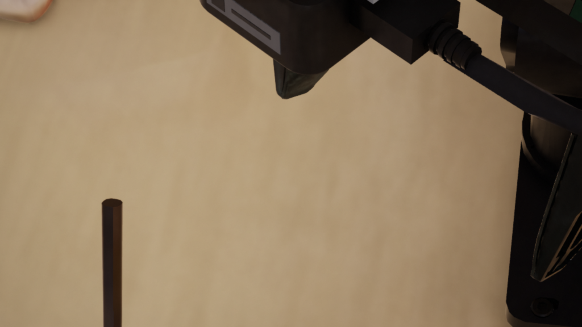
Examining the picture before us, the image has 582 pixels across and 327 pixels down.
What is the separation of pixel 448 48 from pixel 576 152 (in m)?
0.067

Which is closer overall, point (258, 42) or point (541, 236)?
point (258, 42)

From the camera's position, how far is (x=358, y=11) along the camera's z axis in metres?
0.317

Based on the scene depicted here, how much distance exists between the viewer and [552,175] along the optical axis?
0.633 m

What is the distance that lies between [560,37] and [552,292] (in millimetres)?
280

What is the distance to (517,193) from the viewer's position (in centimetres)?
63.9

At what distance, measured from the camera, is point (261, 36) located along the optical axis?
12.91 inches

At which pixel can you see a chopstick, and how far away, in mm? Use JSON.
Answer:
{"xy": [114, 281], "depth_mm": 448}

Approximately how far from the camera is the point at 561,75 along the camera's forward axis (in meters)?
0.543

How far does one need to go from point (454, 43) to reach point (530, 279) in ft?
1.053

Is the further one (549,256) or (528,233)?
(528,233)

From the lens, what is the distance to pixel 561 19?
344 mm

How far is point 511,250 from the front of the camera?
0.622m

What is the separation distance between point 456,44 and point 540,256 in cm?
10.6

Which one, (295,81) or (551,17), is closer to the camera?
(551,17)

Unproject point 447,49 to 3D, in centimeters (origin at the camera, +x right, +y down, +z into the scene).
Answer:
(3.4, -2.5, 31.0)

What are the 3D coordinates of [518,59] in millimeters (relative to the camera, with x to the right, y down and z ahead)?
(88, -40, 543)

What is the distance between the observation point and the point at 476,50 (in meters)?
0.308
